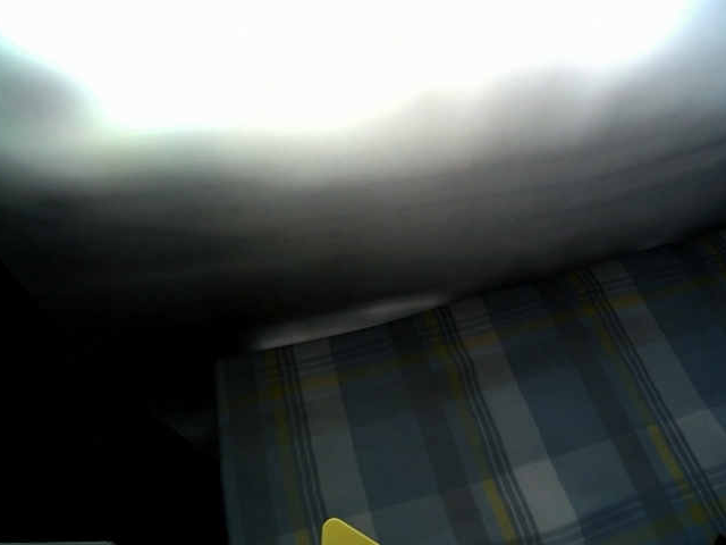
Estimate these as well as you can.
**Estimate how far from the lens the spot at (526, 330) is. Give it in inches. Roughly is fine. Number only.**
12

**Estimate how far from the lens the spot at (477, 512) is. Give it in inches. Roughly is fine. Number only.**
10

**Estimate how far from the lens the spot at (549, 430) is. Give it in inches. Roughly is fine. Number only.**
10

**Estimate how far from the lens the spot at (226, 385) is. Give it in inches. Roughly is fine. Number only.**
11

